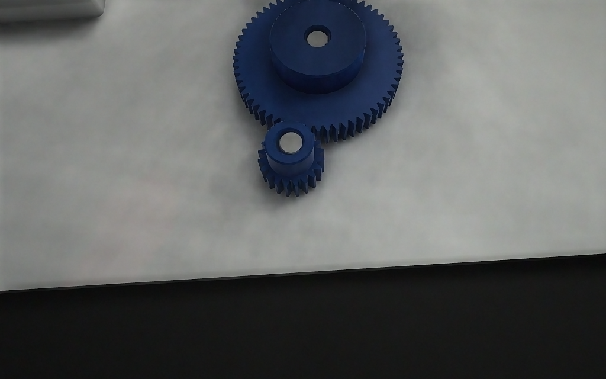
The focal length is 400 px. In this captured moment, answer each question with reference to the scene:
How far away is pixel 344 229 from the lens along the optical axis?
0.133 m

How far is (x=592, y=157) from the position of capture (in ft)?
0.457

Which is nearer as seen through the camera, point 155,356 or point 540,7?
point 155,356

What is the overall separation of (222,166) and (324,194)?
38mm

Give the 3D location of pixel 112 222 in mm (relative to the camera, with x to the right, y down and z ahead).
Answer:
(-66, 11, 137)

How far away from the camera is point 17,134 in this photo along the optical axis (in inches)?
5.92

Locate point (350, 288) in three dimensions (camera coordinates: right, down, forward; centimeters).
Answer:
(1.6, 3.3, 13.3)

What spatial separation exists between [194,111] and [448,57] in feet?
0.331

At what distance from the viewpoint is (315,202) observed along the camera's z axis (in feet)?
0.450

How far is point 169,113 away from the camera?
0.151 meters

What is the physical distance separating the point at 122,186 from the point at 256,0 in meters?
0.095

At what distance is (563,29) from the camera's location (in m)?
0.159

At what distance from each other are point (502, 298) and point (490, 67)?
86 mm

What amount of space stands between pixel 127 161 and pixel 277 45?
0.224 feet

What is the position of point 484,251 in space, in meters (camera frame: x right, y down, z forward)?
(0.059, 0.020, 0.129)

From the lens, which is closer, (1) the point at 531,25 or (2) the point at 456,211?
(2) the point at 456,211

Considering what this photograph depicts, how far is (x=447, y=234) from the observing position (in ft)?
0.432

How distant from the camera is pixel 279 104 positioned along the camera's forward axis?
14.0cm

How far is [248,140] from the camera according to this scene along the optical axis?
0.480 ft

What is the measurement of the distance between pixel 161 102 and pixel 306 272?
8.6 centimetres
